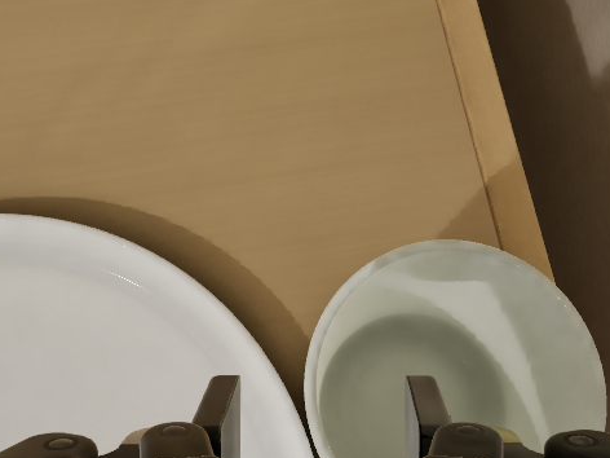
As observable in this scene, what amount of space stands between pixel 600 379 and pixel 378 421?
0.354 feet

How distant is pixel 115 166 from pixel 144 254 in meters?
0.053

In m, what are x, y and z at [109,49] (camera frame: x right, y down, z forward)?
(-0.091, -0.083, 0.388)

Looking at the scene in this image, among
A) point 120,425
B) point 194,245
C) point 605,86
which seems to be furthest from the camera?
point 605,86

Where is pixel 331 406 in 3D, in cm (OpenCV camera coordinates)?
(1.1, 7.0, 33.9)

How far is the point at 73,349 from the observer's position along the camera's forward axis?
0.343 meters

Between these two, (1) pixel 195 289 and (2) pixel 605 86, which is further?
(2) pixel 605 86

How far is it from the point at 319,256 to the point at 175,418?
3.52 inches

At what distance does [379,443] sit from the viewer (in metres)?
0.338

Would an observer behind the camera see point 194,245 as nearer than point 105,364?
No

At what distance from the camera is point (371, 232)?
0.370m

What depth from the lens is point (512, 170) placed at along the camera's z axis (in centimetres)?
37.8

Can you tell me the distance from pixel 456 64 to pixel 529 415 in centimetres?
16.7

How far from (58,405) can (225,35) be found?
0.588 ft

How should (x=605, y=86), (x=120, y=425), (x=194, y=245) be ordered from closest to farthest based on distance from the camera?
(x=120, y=425) → (x=194, y=245) → (x=605, y=86)

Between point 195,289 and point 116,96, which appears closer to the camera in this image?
point 195,289

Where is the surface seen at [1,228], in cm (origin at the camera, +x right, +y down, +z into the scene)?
(-12.3, 0.0, 34.5)

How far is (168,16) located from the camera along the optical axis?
0.394 metres

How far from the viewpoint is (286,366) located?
0.352 meters

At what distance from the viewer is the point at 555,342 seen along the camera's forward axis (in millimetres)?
279

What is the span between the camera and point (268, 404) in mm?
336

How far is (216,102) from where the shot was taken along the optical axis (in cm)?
38.3
